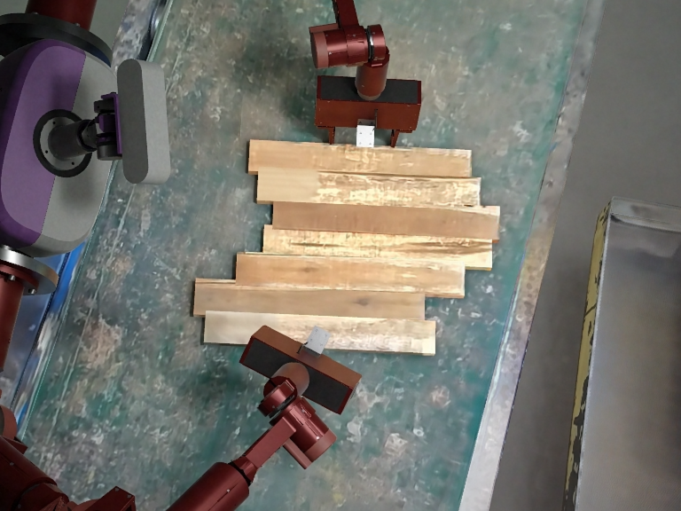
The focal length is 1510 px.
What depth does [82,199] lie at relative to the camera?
2.02 meters

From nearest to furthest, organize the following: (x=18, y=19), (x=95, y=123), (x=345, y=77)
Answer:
(x=95, y=123), (x=18, y=19), (x=345, y=77)

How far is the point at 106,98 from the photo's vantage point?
1899mm

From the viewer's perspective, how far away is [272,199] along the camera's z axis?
2433mm

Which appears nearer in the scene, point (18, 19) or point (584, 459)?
point (18, 19)

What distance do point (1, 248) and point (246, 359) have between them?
1.253 feet

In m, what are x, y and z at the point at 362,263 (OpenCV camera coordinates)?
(0.035, 0.013, 2.407)

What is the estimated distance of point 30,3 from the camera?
211.6 centimetres

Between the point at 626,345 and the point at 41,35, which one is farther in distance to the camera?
the point at 626,345

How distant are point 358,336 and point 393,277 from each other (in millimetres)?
112

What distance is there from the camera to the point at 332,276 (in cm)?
239.8

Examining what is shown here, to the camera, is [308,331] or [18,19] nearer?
[18,19]

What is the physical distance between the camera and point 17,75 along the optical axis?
6.503ft

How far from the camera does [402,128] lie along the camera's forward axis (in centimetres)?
238.7

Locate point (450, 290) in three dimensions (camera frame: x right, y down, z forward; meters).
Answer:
(0.175, 0.056, 2.402)

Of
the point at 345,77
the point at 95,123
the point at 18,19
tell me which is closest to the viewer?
the point at 95,123

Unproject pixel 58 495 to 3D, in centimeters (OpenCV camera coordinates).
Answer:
(-32.9, 28.0, 176.4)

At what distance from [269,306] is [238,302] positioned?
0.05m

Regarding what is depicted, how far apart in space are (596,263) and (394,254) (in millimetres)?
348

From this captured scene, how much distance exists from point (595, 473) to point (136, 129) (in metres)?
0.95

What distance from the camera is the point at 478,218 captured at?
2.44 metres

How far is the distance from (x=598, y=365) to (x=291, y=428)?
2.157ft

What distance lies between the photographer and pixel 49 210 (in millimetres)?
1978
